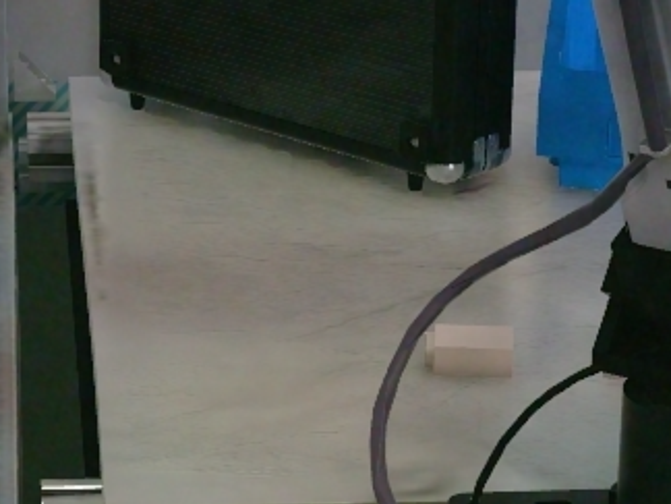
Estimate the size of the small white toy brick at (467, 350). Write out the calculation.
Actual size ≈ 4.3 cm
Endpoints: (425, 350), (513, 350)
Size in pixels = 513 − 425 = 88 px
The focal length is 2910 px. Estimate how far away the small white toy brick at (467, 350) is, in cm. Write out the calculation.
Depth = focal length × actual size / size in pixels = 2910 × 4.3 / 88 = 142.2 cm
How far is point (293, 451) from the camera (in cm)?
133.7
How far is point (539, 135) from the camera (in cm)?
168.9
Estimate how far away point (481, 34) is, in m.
1.66
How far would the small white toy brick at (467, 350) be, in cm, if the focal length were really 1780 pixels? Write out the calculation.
Depth = focal length × actual size / size in pixels = 1780 × 4.3 / 88 = 87.0 cm
